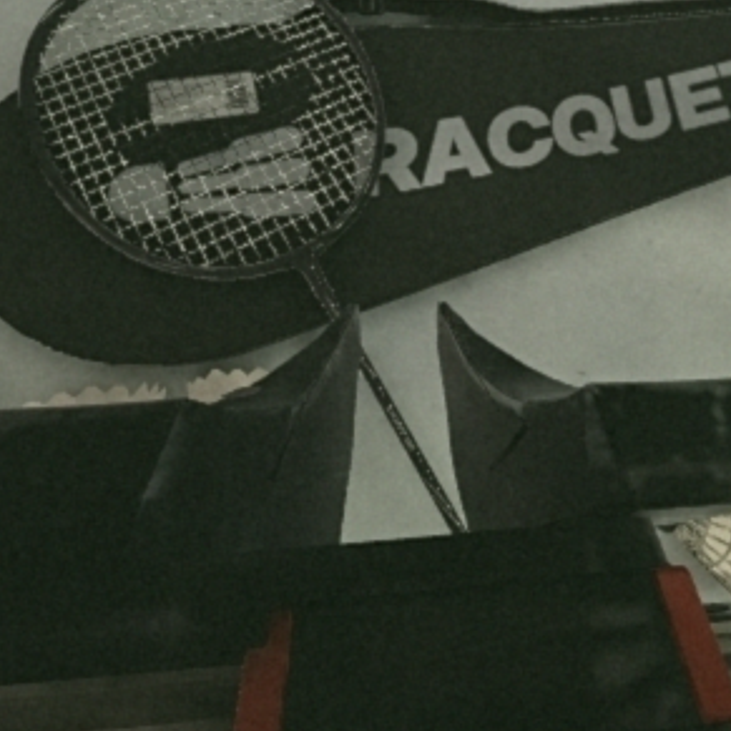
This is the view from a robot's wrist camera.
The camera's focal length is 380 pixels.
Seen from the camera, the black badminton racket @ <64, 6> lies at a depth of 23.5 cm.
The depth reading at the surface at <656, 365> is 21.4 cm.
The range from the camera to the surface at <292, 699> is 3.0 cm.
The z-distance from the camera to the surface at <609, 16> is 20.8 cm.
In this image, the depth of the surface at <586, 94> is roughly 20.9 cm.
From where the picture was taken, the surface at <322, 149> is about 22.6 cm away.
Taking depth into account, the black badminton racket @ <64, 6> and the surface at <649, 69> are 40.4 cm apart.
